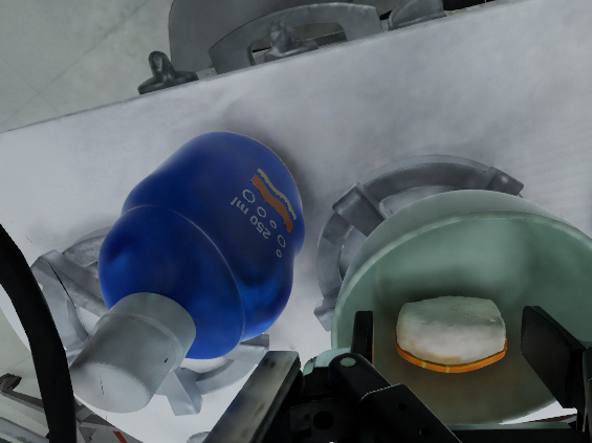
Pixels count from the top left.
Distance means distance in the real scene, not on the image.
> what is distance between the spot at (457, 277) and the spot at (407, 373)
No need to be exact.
6 centimeters
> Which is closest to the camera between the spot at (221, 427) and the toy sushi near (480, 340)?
the spot at (221, 427)
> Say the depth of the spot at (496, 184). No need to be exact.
17 centimeters
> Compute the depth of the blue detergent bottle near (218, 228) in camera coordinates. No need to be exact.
14 centimeters
